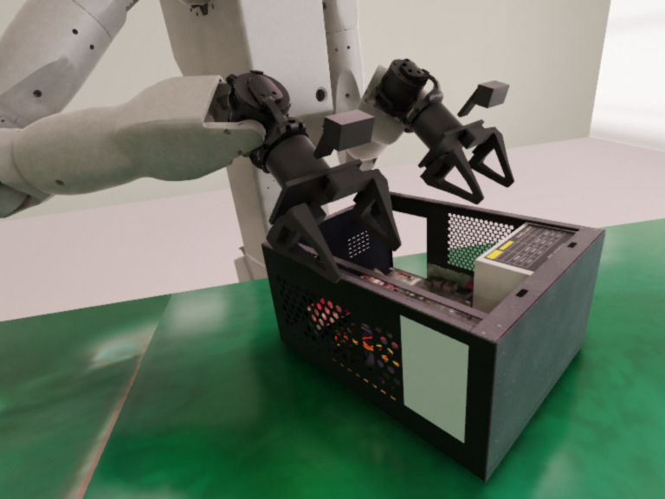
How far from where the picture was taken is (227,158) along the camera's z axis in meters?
0.455

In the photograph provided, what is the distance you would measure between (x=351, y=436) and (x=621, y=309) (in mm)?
471

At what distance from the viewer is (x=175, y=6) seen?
85.0 centimetres

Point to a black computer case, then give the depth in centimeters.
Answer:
(468,370), 34.5 centimeters

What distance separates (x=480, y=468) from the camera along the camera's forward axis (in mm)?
379

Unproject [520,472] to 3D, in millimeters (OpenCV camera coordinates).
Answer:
(190, 225, 394)

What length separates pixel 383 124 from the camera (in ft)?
2.206

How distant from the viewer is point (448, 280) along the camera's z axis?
670mm

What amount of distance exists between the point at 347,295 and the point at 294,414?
0.582 feet

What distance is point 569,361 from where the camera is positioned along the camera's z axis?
0.505 meters

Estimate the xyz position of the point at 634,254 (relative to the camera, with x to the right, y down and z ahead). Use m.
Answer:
(0.582, 0.009, 0.754)

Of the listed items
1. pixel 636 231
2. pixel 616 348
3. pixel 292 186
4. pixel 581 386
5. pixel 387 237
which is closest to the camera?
pixel 292 186

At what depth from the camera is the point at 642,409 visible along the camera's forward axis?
445mm

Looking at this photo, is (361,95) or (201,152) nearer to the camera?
(201,152)

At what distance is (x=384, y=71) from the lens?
1.943 feet

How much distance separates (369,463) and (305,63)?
0.692 meters

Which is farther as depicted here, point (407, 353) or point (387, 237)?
point (387, 237)

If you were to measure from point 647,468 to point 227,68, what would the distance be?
2.807 feet
